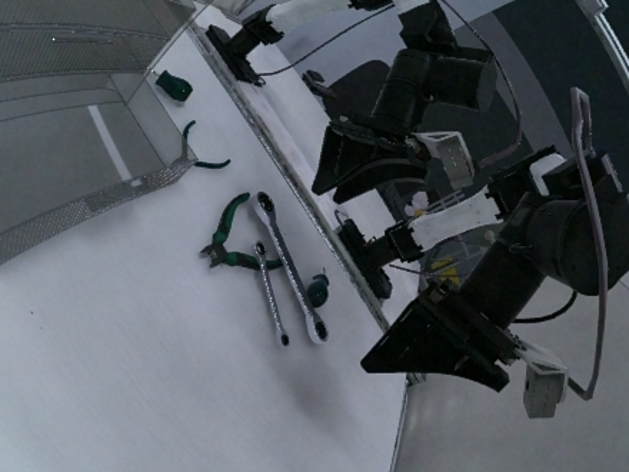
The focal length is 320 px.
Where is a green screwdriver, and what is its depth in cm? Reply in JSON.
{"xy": [182, 93], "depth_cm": 39.9}
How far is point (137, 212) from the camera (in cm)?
29.4
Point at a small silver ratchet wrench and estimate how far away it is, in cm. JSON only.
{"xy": [266, 278], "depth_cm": 39.8}
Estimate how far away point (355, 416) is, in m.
0.45
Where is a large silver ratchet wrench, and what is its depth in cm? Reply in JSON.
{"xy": [258, 202], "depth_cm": 43.9}
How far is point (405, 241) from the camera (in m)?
0.62
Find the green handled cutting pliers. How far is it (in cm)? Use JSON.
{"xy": [243, 259], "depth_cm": 38.1}
